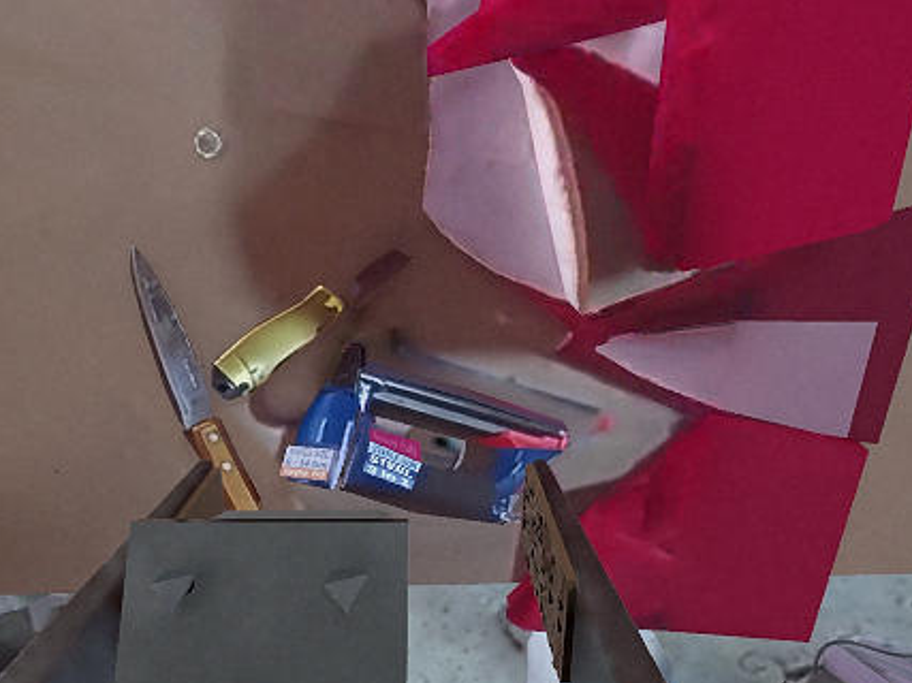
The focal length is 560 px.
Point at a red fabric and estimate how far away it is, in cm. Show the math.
Pixel: (701, 564)
Opposite edges: (589, 508), (839, 547)
Apparent size = √((839 − 589)² + (547 − 508)²) = 253 px
Actual size ≈ 23.7 cm
Depth = focal length × actual size / apparent size = 560 × 23.7 / 253 = 52.5 cm
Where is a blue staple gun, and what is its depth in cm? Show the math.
Pixel: (468, 489)
Opposite edges: (402, 510), (453, 384)
Apparent size = √((453 − 402)² + (510 − 384)²) = 136 px
Actual size ≈ 12.7 cm
Depth = focal length × actual size / apparent size = 560 × 12.7 / 136 = 52.3 cm
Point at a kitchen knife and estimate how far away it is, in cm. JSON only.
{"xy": [156, 306], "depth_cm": 49.2}
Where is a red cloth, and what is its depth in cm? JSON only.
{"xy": [891, 265], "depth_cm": 47.9}
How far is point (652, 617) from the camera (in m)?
0.53
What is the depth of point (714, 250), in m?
0.41
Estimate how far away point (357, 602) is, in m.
0.05
